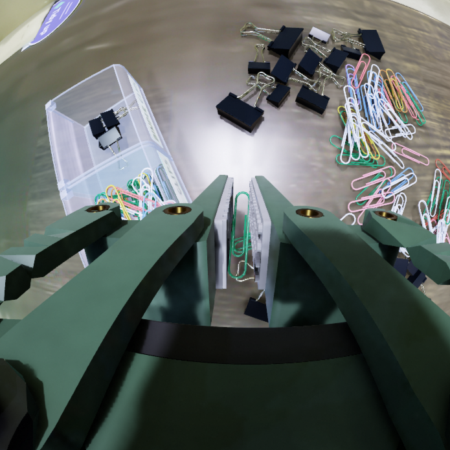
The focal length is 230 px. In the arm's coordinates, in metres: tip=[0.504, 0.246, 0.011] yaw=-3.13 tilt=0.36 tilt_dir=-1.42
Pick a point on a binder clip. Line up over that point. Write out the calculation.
Binder clip: pixel (282, 76)
Going straight down, the gripper lands at: (243, 205)
Gap right in the image ~ 0.031 m
Gap up in the image ~ 0.110 m
Image right, in the arm's axes = (cos(yaw), sin(yaw)) = (cos(-3.13), sin(-3.13)) = (-1.000, -0.012)
Image up, in the arm's axes = (-sin(yaw), cos(yaw)) = (0.012, -1.000)
Move = gap right * image right + gap up * image up = 0.031 * (-1.000, -0.012) + 0.110 * (0.012, -1.000) = (-0.030, -0.110) m
New position = tip + move = (0.504, 0.246) + (-0.030, -0.110) = (0.474, 0.136) m
Length of the move = sqrt((-0.030)**2 + (-0.110)**2) = 0.114 m
Already lined up (within 0.02 m)? 0.114 >= 0.02, so no
